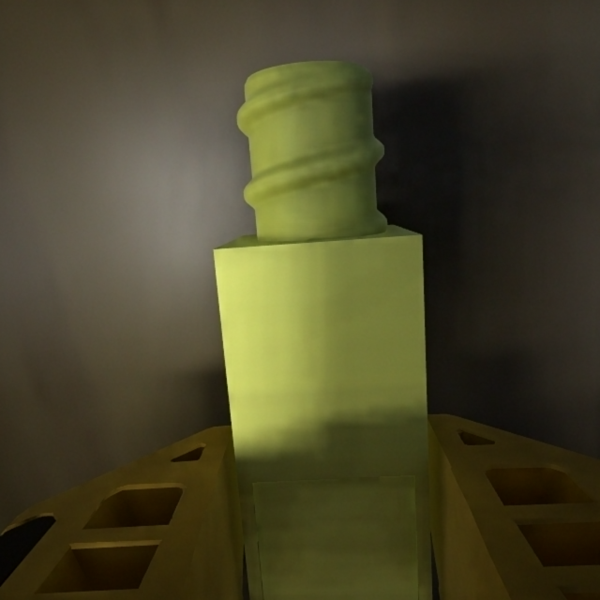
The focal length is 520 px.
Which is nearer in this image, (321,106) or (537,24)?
(321,106)

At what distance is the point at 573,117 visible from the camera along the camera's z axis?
11.2 cm

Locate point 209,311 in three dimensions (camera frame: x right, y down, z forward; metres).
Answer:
(-0.022, 0.003, 0.123)

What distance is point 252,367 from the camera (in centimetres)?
7.7

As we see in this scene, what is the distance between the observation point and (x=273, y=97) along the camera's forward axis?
74mm

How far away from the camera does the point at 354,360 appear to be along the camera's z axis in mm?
76

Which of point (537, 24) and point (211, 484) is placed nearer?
point (211, 484)

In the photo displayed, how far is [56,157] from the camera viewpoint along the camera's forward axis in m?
0.12

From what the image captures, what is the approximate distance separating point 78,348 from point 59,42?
0.07m

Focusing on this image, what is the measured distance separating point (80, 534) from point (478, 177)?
0.334 feet

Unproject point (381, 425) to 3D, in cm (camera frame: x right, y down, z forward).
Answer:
(1.2, 1.9, 7.8)

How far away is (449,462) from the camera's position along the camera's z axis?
73 millimetres

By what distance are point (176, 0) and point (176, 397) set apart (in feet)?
0.29

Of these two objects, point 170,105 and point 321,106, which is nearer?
point 321,106

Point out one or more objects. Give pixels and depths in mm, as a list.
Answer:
- yellow table leg [342, 494]: 81 mm

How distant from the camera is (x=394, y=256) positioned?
2.88 inches

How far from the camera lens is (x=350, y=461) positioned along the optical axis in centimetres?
7.9

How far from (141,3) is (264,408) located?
0.294 ft
